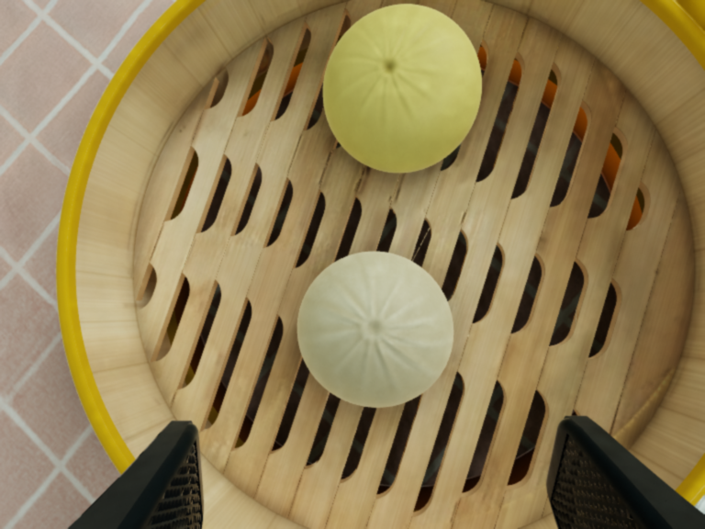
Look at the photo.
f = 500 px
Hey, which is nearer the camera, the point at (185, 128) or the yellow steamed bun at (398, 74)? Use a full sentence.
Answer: Depth-wise, of the point at (185, 128) and the yellow steamed bun at (398, 74), the nearer is the yellow steamed bun at (398, 74).
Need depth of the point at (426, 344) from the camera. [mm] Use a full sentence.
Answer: The point at (426, 344) appears at a camera distance of 148 mm.
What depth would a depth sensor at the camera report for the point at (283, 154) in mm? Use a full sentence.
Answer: The point at (283, 154) appears at a camera distance of 196 mm.
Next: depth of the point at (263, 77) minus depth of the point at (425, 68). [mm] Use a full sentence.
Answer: The depth offset of the point at (263, 77) relative to the point at (425, 68) is 70 mm.
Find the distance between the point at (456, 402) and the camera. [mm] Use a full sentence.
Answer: The z-distance from the camera to the point at (456, 402) is 205 mm.
